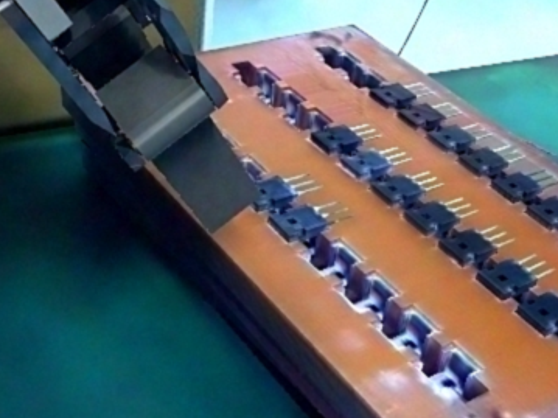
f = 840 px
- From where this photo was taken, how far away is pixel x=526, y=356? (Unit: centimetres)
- The distance between the lens and pixel x=526, y=356 is 30.5 cm.
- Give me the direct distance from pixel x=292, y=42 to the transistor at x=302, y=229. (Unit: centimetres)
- The distance from pixel x=292, y=42 to the transistor at x=302, y=229 is 18.2 cm.
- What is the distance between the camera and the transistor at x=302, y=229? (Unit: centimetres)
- The transistor at x=302, y=229 has a depth from the camera of 35.2 cm.
